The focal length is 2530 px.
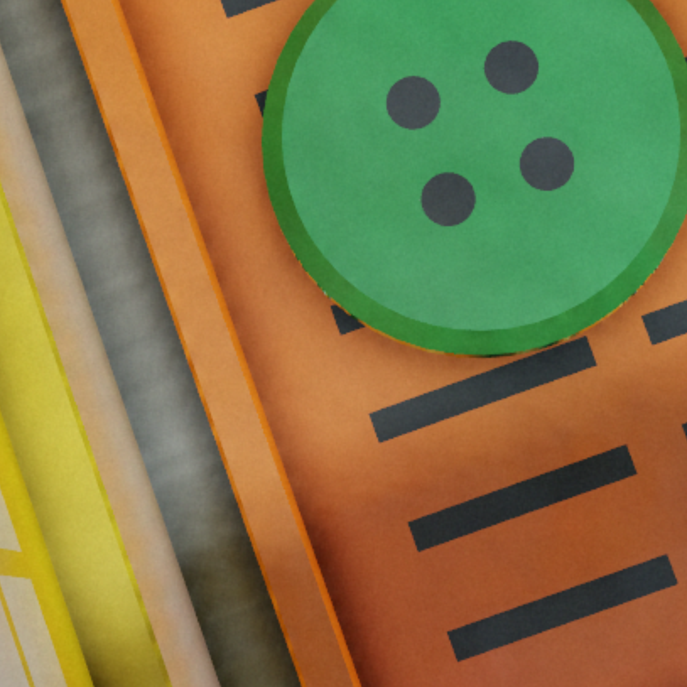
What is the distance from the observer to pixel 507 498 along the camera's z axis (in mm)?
175

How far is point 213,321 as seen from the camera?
16.7cm

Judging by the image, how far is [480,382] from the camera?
17.6 cm

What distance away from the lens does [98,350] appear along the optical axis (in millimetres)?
177

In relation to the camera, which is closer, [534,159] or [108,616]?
[108,616]

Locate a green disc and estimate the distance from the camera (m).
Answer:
[488, 186], 0.172 m

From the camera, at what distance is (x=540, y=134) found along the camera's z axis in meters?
0.172

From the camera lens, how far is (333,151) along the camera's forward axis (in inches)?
6.81

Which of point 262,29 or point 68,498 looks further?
point 262,29

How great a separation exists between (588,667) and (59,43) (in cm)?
5.9

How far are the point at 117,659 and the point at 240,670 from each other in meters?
0.028

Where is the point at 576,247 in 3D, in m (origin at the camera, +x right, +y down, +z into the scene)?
(0.016, -0.006, 0.171)

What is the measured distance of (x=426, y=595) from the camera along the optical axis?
0.571 ft

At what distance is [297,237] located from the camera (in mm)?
173

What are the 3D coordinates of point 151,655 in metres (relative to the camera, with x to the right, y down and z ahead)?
(-0.011, 0.019, 0.151)

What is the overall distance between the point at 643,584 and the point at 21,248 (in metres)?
0.050

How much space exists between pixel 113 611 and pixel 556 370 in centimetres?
4.0

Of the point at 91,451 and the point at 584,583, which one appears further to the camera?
the point at 584,583
